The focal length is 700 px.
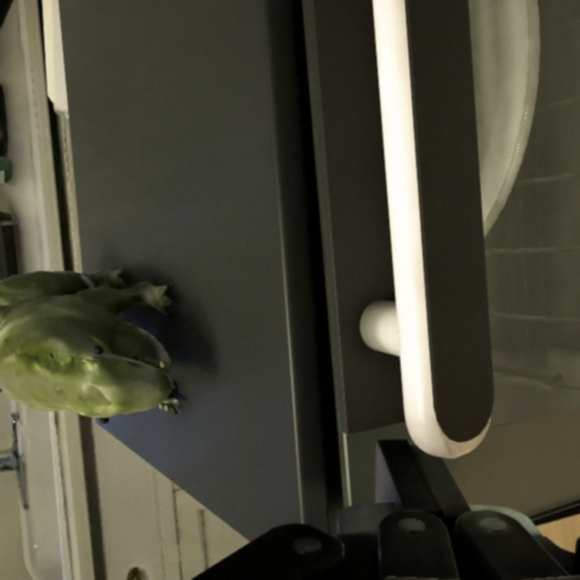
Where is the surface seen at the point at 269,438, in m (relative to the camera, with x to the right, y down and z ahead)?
(-0.005, 0.040, 0.186)

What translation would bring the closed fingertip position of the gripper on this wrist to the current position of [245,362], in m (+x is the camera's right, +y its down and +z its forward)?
(-0.040, -0.025, 0.031)

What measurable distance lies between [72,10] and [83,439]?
1.249 metres

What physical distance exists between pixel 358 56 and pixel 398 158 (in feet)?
0.160

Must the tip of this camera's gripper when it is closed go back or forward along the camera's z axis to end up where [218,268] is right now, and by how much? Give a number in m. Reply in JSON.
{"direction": "forward", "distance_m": 0.040}

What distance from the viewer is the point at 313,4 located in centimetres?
15.6

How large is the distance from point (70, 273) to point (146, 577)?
4.582 feet

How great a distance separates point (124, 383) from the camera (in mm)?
189

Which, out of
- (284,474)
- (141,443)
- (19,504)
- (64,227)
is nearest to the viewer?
(284,474)

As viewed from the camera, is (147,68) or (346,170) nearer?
(346,170)

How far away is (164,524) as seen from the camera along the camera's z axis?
1529 mm

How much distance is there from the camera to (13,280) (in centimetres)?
26.4

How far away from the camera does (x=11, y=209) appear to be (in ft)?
5.549

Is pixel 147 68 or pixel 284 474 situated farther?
pixel 147 68

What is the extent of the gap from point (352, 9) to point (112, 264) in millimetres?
176

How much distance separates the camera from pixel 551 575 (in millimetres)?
103

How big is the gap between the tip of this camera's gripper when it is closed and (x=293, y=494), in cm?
3.0

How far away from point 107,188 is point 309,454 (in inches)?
6.69

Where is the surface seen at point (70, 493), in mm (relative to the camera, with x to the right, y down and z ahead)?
(-440, 408, 1400)

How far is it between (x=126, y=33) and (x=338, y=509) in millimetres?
183

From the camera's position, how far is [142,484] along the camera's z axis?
4.932 feet

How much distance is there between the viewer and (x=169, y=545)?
1.534 meters

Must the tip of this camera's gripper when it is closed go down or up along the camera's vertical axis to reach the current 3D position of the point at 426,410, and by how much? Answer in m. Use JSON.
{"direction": "up", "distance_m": 0.024}

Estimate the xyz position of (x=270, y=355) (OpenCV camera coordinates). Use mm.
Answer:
(-5, 17, 181)

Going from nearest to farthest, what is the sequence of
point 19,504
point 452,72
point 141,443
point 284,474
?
point 452,72, point 284,474, point 141,443, point 19,504

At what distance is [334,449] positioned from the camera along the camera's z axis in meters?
0.187

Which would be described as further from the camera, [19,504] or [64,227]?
[19,504]
